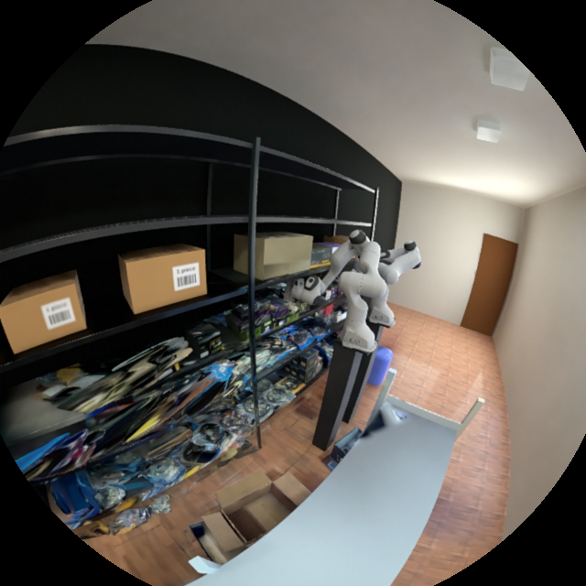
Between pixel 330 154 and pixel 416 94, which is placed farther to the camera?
pixel 330 154

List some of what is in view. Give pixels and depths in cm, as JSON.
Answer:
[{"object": "brown carton", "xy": [47, 309], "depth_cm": 41.3}, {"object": "beige carton", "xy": [286, 255], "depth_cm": 124.8}]

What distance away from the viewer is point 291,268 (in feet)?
4.323

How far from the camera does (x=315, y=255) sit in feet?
4.823

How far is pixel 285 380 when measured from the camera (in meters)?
1.938

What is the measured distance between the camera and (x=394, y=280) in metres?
1.311

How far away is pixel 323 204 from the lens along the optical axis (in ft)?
6.753

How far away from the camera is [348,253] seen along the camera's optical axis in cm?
135.3

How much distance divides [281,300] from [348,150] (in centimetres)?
196.6

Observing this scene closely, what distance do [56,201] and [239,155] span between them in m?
0.944

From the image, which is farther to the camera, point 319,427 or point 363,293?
point 319,427

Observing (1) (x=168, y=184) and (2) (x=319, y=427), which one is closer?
(1) (x=168, y=184)

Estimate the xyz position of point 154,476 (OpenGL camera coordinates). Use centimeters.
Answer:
(-85.3, -112.9, -85.5)

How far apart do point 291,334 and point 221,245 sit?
2.840ft

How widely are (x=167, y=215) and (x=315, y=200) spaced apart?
4.441ft

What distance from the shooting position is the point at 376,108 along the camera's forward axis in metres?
1.280

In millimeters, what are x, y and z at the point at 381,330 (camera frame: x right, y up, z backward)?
(651, -280, -1547)

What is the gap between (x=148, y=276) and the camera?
0.715m
